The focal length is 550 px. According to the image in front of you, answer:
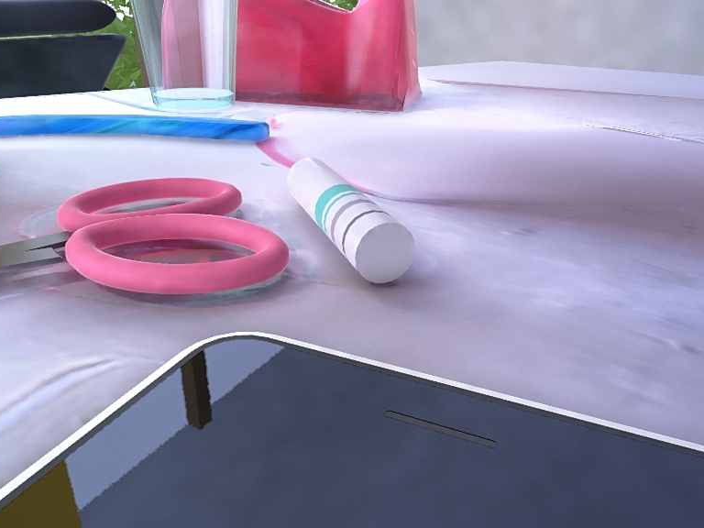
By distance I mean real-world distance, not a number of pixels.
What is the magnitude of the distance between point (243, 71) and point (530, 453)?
37.7 centimetres

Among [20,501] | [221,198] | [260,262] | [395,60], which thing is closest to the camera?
[20,501]

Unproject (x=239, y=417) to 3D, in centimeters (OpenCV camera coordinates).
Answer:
(-1.4, 1.9, 6.7)

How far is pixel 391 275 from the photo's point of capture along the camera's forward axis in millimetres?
131

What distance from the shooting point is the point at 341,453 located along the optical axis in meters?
0.062

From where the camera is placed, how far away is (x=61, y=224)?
149 millimetres

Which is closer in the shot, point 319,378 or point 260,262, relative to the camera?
point 319,378

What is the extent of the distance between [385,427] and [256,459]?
0.016 m

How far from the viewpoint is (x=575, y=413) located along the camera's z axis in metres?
0.069

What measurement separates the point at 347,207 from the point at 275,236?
0.063ft

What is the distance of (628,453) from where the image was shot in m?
0.063

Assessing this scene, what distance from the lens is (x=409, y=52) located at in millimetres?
379

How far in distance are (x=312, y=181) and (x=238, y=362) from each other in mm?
92

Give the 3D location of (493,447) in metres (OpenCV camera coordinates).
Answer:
(0.016, 0.021, 0.063)

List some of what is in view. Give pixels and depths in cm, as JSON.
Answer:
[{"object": "pink scissors", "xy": [93, 234], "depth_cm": 13.7}, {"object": "blue curved strip", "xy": [82, 121], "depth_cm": 28.0}, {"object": "white glue stick", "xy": [344, 211], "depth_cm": 13.7}]

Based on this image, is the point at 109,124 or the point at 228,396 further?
the point at 109,124

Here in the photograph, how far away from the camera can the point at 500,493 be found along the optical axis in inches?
2.25

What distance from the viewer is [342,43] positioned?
0.373 m
